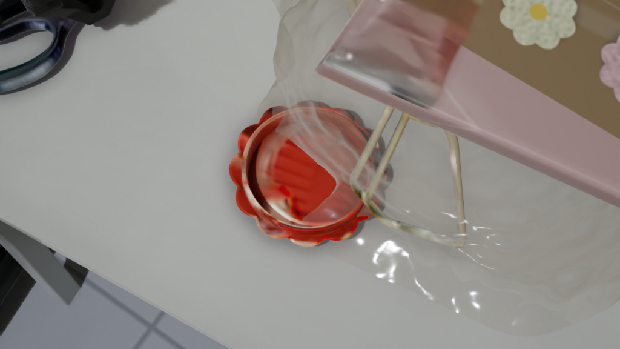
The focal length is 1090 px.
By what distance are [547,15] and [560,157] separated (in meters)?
0.067

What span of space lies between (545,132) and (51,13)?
0.862 feet

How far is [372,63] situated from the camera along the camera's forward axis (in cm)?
47.1

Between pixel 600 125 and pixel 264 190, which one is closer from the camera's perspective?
pixel 600 125

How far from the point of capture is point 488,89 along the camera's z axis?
0.467 m

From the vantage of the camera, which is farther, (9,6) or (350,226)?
(9,6)

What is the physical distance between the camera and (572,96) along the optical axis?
465mm

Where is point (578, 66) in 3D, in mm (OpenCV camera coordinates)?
(116, -47, 470)

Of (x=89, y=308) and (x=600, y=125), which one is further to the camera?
(x=89, y=308)

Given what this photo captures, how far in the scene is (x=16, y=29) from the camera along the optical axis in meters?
0.616

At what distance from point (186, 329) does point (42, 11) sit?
0.815 m

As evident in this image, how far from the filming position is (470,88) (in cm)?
46.7

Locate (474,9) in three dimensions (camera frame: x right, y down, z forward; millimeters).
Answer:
(72, -73, 481)

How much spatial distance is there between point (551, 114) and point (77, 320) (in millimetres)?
966

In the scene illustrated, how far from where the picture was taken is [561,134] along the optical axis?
0.458 metres

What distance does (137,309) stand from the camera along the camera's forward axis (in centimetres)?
132.8

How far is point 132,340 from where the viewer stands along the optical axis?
131.4 cm
